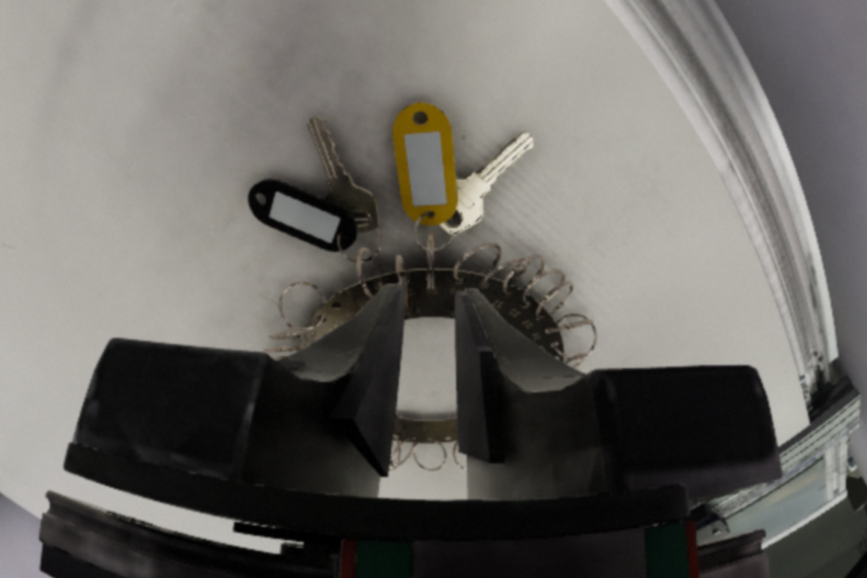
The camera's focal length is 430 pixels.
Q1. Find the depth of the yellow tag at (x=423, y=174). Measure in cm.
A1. 16.1 centimetres

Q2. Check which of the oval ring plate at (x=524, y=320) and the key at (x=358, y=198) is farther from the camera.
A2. the oval ring plate

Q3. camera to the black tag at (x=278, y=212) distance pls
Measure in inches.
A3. 6.7 inches

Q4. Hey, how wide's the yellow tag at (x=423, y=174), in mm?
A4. 22 millimetres

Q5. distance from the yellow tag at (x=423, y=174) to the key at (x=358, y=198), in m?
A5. 0.028 metres

